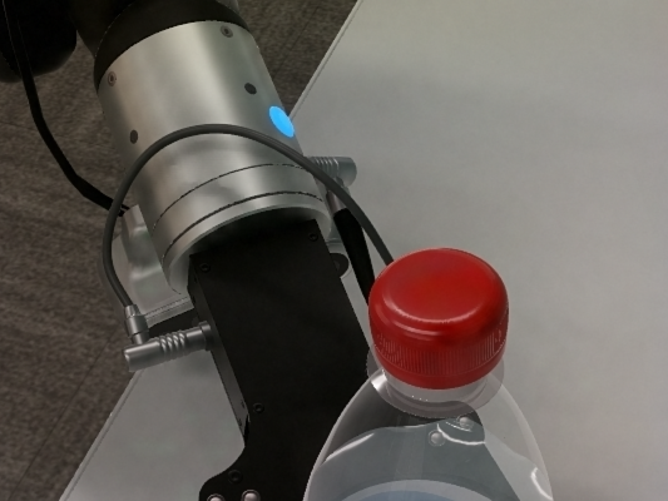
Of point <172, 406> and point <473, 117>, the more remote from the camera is point <473, 117>.
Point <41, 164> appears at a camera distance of 1.920m.
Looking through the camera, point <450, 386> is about 0.393m away.
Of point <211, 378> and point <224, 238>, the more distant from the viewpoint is point <211, 378>.
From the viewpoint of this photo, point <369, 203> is 0.758m away.
